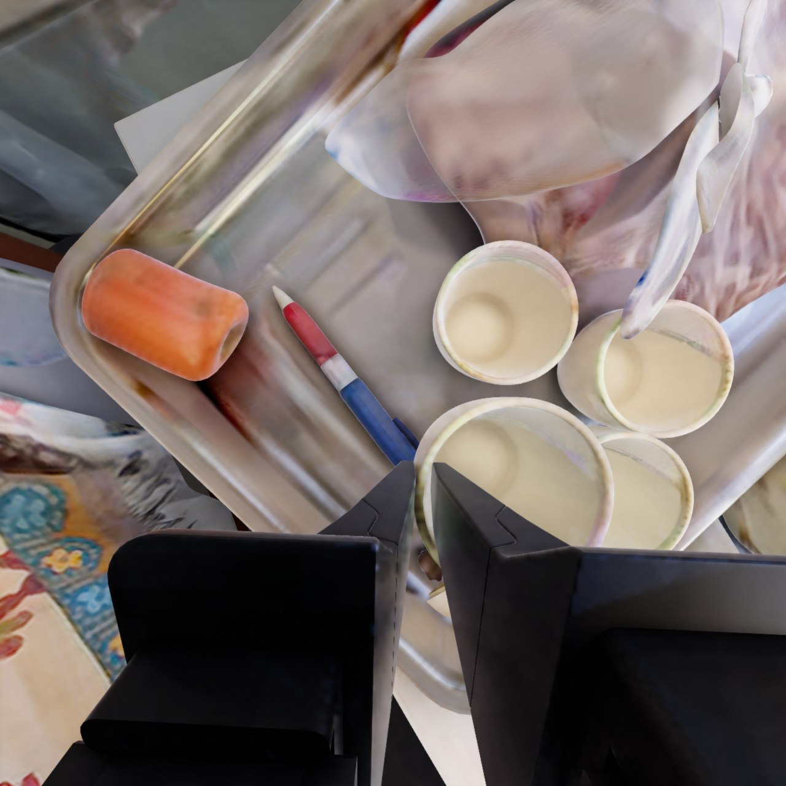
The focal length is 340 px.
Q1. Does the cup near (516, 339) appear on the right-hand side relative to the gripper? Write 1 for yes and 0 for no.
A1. 1

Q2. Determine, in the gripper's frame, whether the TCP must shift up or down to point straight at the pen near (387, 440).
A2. In the end effector's frame, pointing straight at the pen near (387, 440) requires the gripper to move down.

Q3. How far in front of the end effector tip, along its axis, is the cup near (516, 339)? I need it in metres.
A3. The cup near (516, 339): 0.077 m.

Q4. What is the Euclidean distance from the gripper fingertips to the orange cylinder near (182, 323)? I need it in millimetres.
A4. My estimate: 113 mm.

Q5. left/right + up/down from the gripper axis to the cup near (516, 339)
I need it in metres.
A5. Move 0.053 m to the right and 0.036 m up.

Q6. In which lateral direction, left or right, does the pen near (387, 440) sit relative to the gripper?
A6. Left, as far as I can tell.

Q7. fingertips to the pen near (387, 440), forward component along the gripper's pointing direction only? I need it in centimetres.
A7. 6.2 cm from the fingertips.

